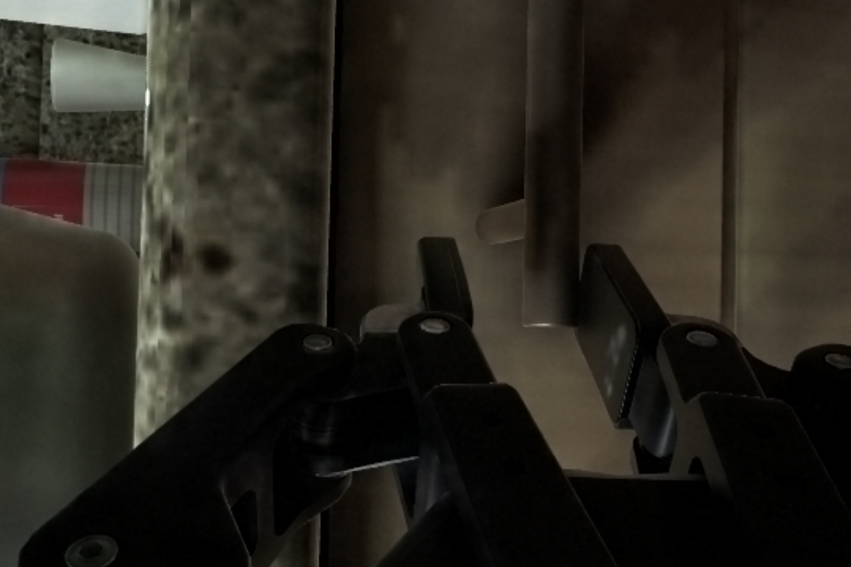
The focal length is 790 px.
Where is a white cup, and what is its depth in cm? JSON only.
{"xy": [100, 70], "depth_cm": 53.1}
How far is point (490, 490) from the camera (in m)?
0.084
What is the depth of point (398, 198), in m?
0.196
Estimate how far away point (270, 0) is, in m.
0.157
